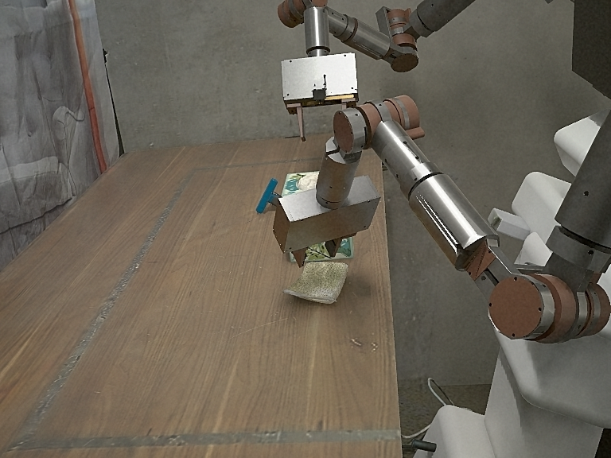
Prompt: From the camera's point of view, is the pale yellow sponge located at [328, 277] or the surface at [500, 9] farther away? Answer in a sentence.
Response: Of the pair the surface at [500, 9] and the pale yellow sponge located at [328, 277], the one farther out is the surface at [500, 9].

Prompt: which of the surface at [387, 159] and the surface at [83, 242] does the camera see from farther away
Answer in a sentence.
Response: Out of the surface at [387, 159] and the surface at [83, 242], the one further from the camera is the surface at [83, 242].

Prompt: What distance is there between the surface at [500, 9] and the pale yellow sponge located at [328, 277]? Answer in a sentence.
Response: The distance of the surface at [500, 9] from the pale yellow sponge located at [328, 277] is about 3.4 feet.

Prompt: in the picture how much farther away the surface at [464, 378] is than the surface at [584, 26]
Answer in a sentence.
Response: Relative to the camera, the surface at [464, 378] is deeper than the surface at [584, 26] by 3.6 feet.

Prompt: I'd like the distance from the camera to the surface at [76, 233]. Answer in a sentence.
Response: In camera coordinates, the surface at [76, 233] has a depth of 4.8 feet.

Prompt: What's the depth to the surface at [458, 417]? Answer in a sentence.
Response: From the lens, the surface at [458, 417] is about 4.8 feet away.

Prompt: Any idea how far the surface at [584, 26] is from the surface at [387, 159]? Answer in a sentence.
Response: The surface at [584, 26] and the surface at [387, 159] are 1.7 feet apart.

